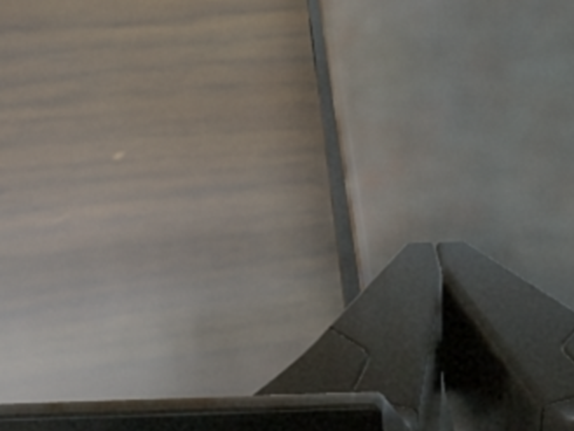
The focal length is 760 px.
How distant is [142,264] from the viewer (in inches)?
7.20

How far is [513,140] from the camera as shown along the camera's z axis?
0.131 meters

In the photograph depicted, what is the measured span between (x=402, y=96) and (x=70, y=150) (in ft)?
0.285

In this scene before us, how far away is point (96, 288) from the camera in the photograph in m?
0.182

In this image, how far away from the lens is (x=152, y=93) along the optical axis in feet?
0.611

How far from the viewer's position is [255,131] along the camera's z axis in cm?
18.6

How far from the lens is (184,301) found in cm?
18.2

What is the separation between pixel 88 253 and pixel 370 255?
8.3 centimetres

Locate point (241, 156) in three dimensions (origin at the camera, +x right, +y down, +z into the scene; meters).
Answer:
(-0.010, -0.014, 0.185)

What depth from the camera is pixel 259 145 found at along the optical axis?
0.608 feet

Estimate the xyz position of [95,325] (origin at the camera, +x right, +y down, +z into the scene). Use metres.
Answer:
(-0.044, 0.026, 0.182)

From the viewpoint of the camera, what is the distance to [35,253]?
7.20 inches

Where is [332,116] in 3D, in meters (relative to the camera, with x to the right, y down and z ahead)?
(0.011, -0.023, 0.175)

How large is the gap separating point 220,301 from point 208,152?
35mm

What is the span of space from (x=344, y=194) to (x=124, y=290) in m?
0.056

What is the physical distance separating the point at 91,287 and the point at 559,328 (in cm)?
13.2

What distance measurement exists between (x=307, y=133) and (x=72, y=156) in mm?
55

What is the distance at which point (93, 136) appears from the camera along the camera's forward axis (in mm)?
185
